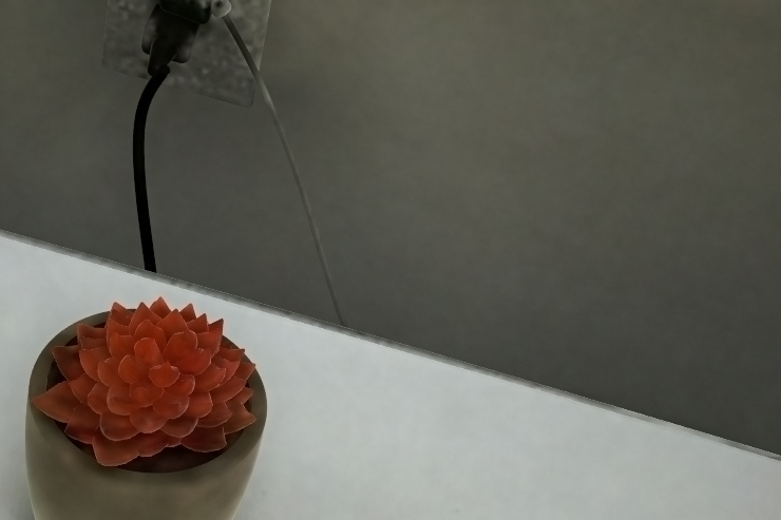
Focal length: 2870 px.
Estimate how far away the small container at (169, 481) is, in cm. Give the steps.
Actual size ≈ 6.0 cm
Edge pixels: (25, 445), (260, 445)
Size in pixels = 260 - 25 = 235 px
Depth = focal length * actual size / size in pixels = 2870 * 6.0 / 235 = 73.3 cm
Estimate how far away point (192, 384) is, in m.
0.716
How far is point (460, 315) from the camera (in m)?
1.367
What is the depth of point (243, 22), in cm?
127.0
